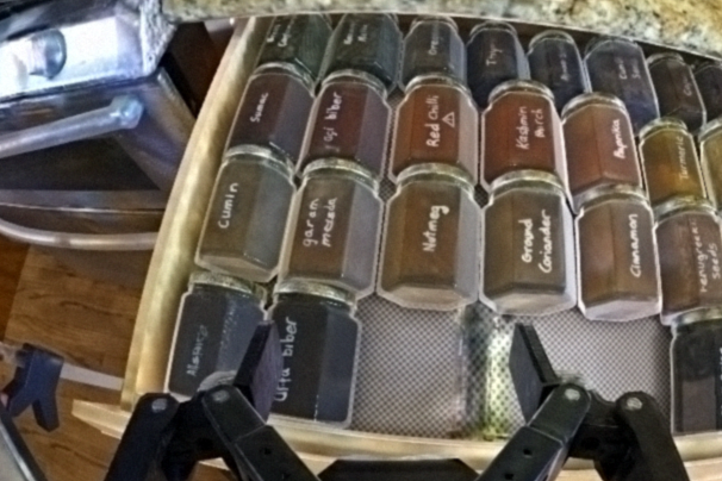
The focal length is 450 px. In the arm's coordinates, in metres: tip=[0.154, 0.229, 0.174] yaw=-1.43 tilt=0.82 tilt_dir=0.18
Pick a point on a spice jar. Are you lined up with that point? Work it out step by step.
Spice jar: at (436, 276)
Spot straight below the gripper: (405, 376)
Gap right in the image ≈ 0.024 m
Gap up in the image ≈ 0.060 m
Image right, in the arm's axes = (cos(yaw), sin(yaw)) = (cos(-1.43), sin(-1.43)) = (0.140, -0.990)
Image up, in the arm's axes = (-sin(yaw), cos(yaw)) = (0.990, 0.140)
Move = gap right × image right + gap up × image up = 0.024 × (0.140, -0.990) + 0.060 × (0.990, 0.140) = (0.063, -0.015) m
Target = tip + move = (0.154, 0.229) + (0.063, -0.015) = (0.217, 0.214) m
Distance to move = √(0.063² + (-0.015)²) = 0.065 m
Lined up (within 0.02 m)? 0.065 ≥ 0.02, so no
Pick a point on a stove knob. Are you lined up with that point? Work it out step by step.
Stove knob: at (51, 52)
Spot straight below the gripper: (405, 376)
Gap right in the image ≈ -0.336 m
Gap up in the image ≈ 0.258 m
Image right, in the arm's axes = (cos(yaw), sin(yaw)) = (cos(-1.43), sin(-1.43)) = (0.140, -0.990)
Image up, in the arm's axes = (-sin(yaw), cos(yaw)) = (0.990, 0.140)
Move = gap right × image right + gap up × image up = -0.336 × (0.140, -0.990) + 0.258 × (0.990, 0.140) = (0.208, 0.369) m
Target = tip + move = (0.154, 0.229) + (0.208, 0.369) = (0.362, 0.598) m
Distance to move = √(0.208² + 0.369²) = 0.424 m
Lined up (within 0.02 m)? 0.424 ≥ 0.02, so no
